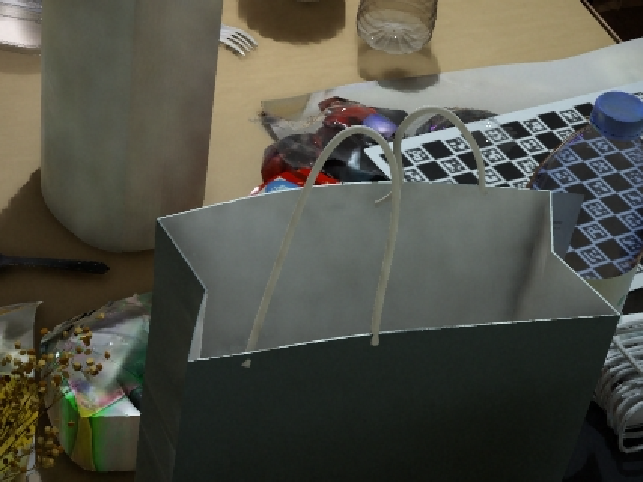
Looking through the camera, pixel (x=496, y=449) is about 81.8 cm away.
Straight-line distance, the dried flowers at pixel (x=27, y=368) to pixel (x=396, y=306): 22.3 cm.
A string stretched from pixel (x=413, y=315) to the grey paper bag at pixel (x=324, y=365) would measure 15.4 cm.
Pixel (x=413, y=315) sits deeper in the scene than the grey paper bag at pixel (x=324, y=365), by 14.4 cm.
Taking depth into account, pixel (x=479, y=67) and pixel (x=301, y=330) are 54.9 cm apart.
The dried flowers at pixel (x=27, y=368) appears at a camera distance of 75.3 cm.
